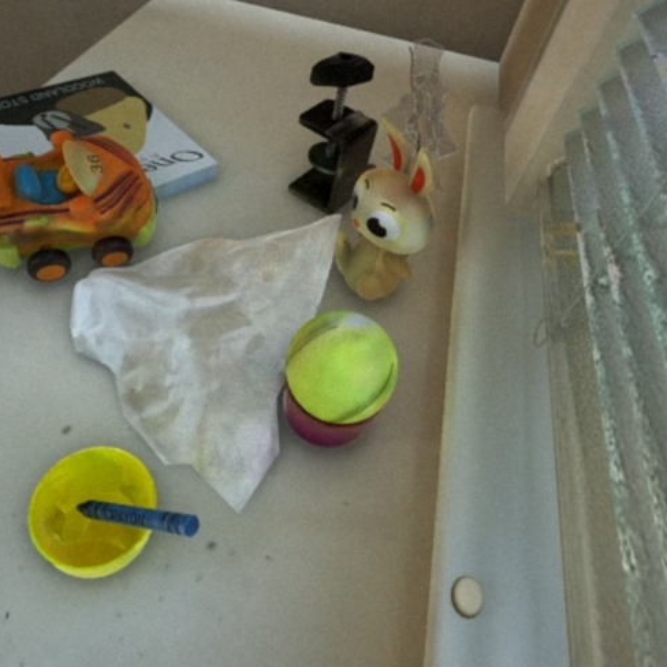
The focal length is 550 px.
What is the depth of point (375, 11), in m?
0.737
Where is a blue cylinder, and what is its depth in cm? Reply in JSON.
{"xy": [181, 524], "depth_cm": 23.4}
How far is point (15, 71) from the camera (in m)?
0.948
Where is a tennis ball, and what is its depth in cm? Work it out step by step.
Location: (328, 350)
Endpoints: (341, 310), (341, 423)
Apparent span = 423 - 310 = 113 px
Physical span ≈ 5.9 cm
Distance = focal length × physical span / apparent span = 550 × 5.9 / 113 = 28.7 cm
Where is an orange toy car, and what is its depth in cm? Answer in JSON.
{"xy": [22, 211], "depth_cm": 35.8}
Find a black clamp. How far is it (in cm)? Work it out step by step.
Location: (357, 137)
Endpoints: (316, 207), (356, 54)
Apparent span = √((356 - 316)² + (207 - 54)²) = 158 px
Physical span ≈ 12.9 cm
Distance = focal length × physical span / apparent span = 550 × 12.9 / 158 = 44.9 cm
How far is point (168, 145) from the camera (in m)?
0.494
